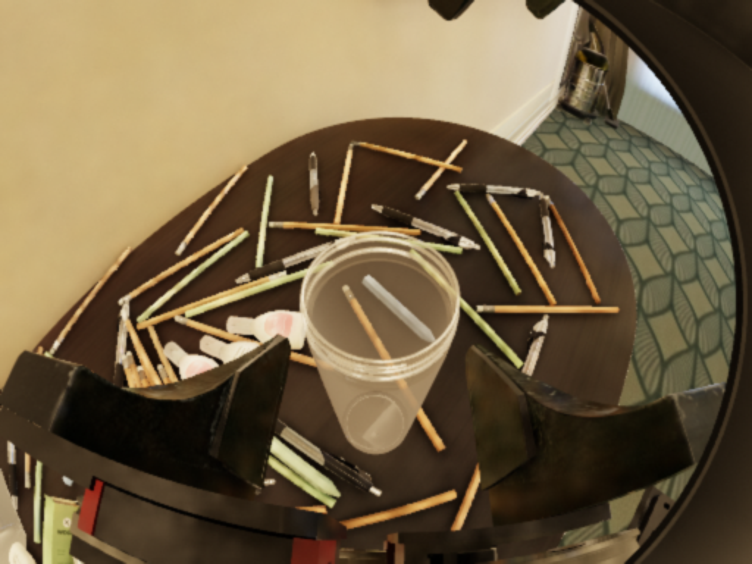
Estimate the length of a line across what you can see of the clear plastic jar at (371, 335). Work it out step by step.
Actual size ≈ 5.3 cm
Opposite edges: (299, 300), (439, 369)
Apparent size = √((439 - 299)² + (369 - 300)²) = 156 px
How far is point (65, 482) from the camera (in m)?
0.194
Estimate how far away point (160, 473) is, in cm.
5.4
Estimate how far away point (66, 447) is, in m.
0.028
